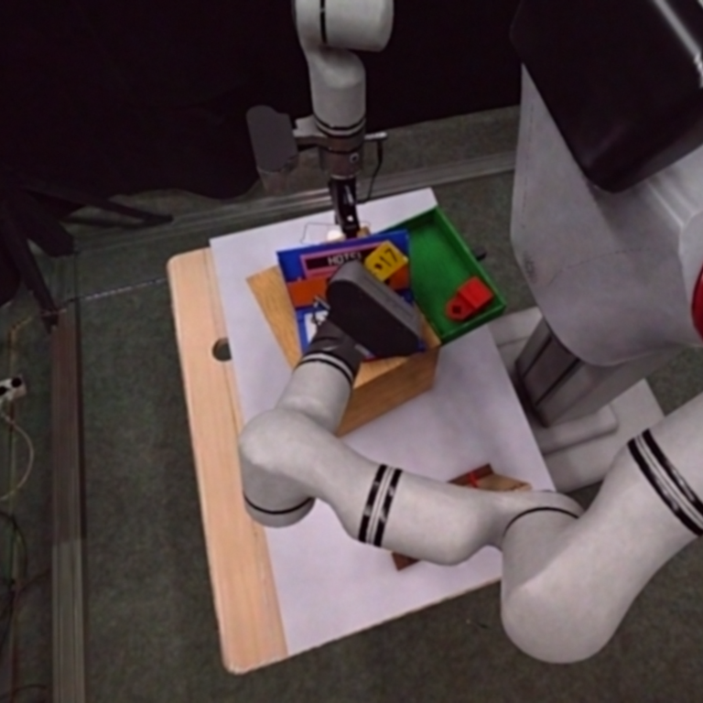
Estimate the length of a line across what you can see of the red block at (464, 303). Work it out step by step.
Actual span ~ 7.8 cm
Opposite edges: (448, 317), (485, 287)
Apparent span = sqrt((485 - 448)**2 + (317 - 287)**2) = 48 px
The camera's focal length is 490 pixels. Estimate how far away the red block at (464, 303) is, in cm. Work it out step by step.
Depth = focal length * actual span / apparent span = 490 * 7.8 / 48 = 79.6 cm
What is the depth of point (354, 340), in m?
0.45
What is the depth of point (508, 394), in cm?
93.5
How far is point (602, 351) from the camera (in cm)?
54.9
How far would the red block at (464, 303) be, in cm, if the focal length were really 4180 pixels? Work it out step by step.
Depth = focal length * actual span / apparent span = 4180 * 7.8 / 48 = 679.2 cm
